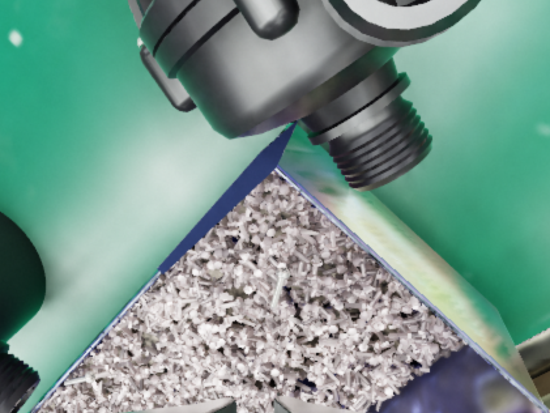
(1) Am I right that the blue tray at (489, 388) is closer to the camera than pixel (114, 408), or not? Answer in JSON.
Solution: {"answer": true}
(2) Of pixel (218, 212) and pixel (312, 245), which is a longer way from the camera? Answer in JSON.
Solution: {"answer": "pixel (312, 245)"}
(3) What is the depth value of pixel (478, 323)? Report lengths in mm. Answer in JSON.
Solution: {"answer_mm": 173}
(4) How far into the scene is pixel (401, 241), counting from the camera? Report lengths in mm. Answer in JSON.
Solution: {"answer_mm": 180}
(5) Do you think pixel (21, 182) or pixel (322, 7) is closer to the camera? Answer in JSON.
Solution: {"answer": "pixel (322, 7)"}
